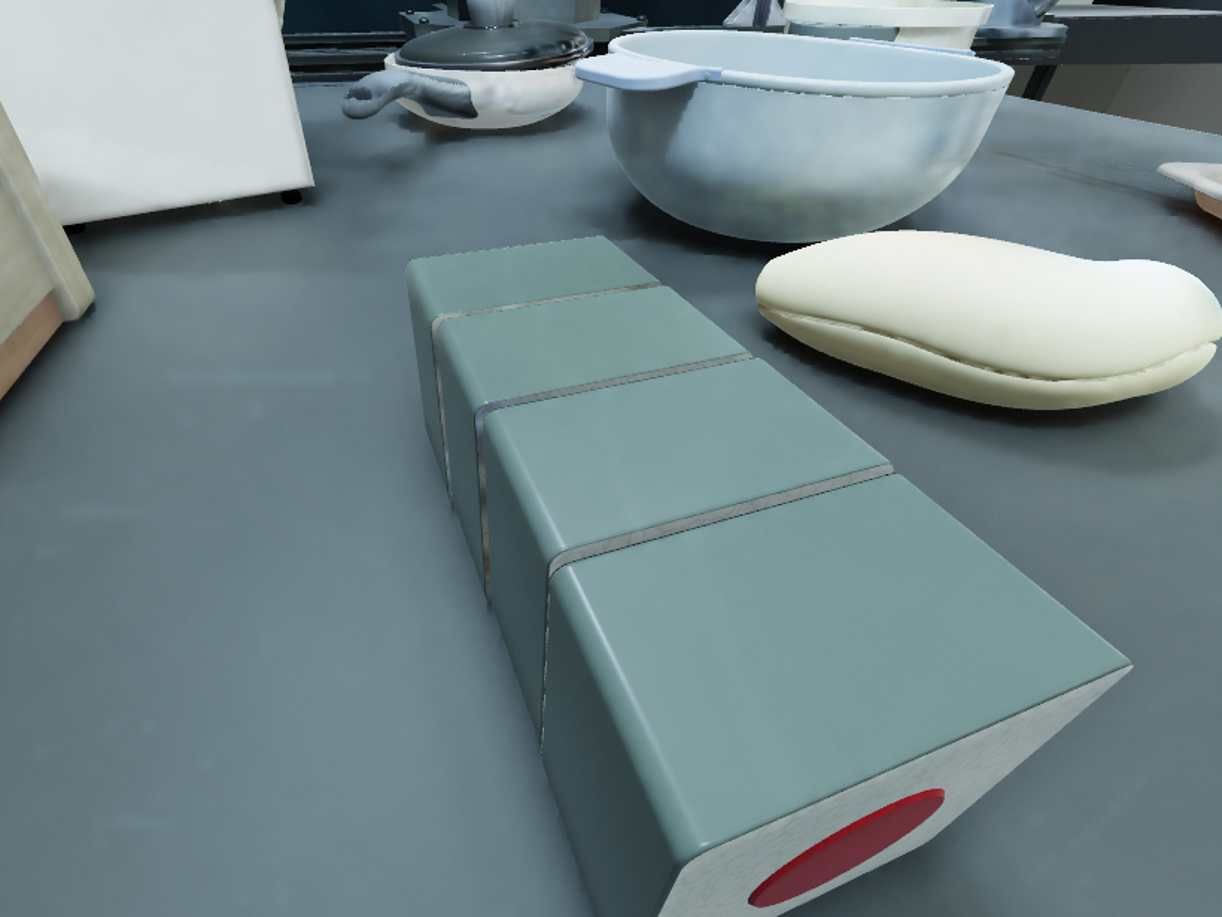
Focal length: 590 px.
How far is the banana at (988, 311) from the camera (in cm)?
11.5
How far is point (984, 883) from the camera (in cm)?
6.2
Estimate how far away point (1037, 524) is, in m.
0.103
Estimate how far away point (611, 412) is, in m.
0.065
